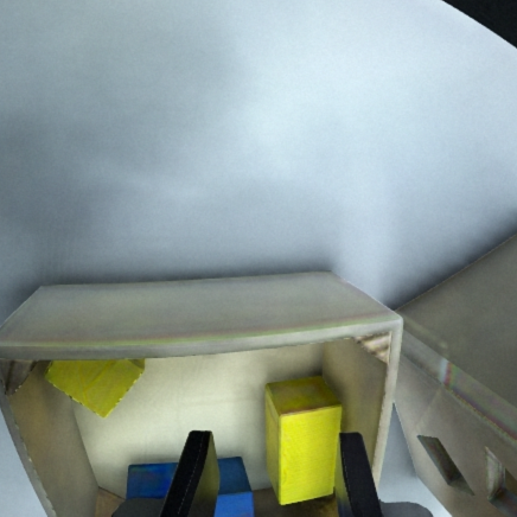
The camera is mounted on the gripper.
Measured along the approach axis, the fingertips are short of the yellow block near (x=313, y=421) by forty-eight millimetres.
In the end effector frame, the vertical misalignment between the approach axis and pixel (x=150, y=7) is one hundred fifty millimetres up.
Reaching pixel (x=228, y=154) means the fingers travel twenty-two millimetres left, eighty-six millimetres up and seventy-one millimetres forward.
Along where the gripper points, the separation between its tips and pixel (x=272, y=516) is forty-eight millimetres.
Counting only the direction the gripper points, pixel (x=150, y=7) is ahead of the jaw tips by sixty-two millimetres.
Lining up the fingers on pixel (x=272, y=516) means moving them six millimetres left and ninety-three millimetres down.
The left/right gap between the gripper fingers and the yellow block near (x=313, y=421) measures fourteen millimetres right.
